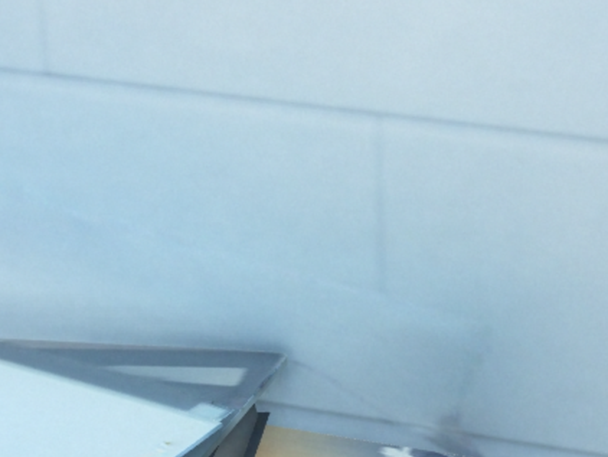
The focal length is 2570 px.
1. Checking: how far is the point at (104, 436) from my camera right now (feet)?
4.6
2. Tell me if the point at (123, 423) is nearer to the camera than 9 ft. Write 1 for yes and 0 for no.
1
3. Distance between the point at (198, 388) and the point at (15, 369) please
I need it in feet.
0.4
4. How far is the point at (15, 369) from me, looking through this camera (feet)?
4.9
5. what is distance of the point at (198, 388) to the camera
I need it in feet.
4.8
